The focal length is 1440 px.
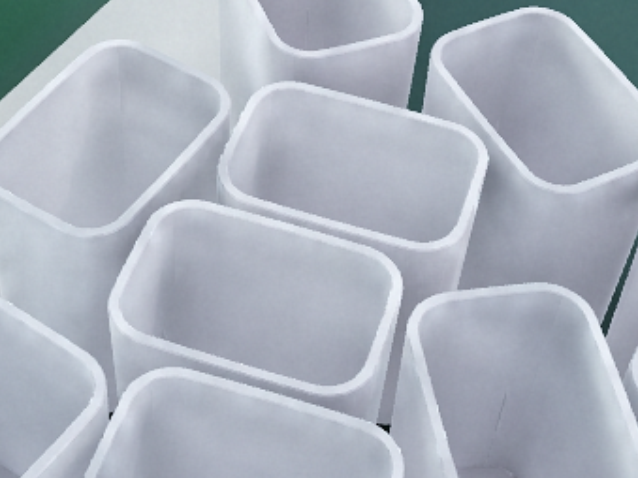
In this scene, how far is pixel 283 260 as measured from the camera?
9.28 inches

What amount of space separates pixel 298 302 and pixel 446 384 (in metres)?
0.029

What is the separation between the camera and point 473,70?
0.890ft

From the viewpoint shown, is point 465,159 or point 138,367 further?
point 465,159

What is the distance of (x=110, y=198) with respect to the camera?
283 mm

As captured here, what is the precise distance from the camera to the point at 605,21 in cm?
34.9

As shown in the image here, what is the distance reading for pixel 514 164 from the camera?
0.242 m

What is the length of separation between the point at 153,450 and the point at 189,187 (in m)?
0.047

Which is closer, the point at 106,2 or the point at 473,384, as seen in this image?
the point at 473,384

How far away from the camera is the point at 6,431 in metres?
0.247

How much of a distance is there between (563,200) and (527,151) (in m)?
0.053

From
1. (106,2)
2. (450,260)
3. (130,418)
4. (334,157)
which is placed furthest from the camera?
(106,2)

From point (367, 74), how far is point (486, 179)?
0.031 metres

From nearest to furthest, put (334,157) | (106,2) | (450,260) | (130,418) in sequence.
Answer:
1. (130,418)
2. (450,260)
3. (334,157)
4. (106,2)

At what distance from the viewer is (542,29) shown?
0.270m

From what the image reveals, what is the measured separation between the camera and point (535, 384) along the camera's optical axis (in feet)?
0.798

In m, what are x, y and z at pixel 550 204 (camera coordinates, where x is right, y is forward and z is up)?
(0.039, 0.241, 0.006)

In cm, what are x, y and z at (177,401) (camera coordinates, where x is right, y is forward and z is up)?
(-2.1, 21.6, -2.5)

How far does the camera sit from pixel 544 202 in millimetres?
241

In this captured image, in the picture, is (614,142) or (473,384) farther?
(614,142)

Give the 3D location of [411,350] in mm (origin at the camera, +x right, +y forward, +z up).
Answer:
(14, 217, -17)

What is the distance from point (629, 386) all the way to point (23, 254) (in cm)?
10.1

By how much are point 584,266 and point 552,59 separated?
4.1cm
